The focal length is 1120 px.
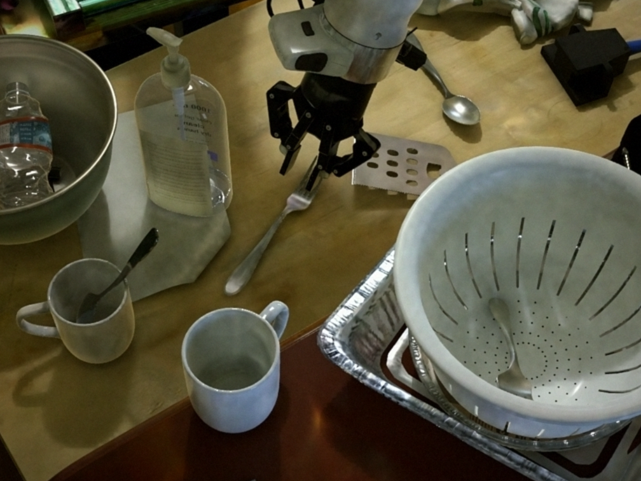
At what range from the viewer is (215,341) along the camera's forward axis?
995 millimetres

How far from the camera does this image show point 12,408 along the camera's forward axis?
1.184 m

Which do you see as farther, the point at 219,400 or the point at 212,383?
the point at 212,383

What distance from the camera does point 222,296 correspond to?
1268 mm

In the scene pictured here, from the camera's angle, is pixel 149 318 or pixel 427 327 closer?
pixel 427 327

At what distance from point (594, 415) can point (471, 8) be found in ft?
2.585

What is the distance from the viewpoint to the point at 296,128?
1.206 metres

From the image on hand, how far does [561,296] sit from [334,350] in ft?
0.757

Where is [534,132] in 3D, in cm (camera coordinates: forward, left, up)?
(141.4, -27.1, 13.7)

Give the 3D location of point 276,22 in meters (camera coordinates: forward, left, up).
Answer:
(1.103, 0.043, 0.215)

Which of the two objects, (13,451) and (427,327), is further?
(13,451)

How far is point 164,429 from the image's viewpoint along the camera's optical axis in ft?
3.294

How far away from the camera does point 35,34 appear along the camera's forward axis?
158.3 centimetres

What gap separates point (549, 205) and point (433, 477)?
0.266 m

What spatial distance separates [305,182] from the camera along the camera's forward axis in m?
1.360

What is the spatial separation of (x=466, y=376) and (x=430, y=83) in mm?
675

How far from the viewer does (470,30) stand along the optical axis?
4.951 feet
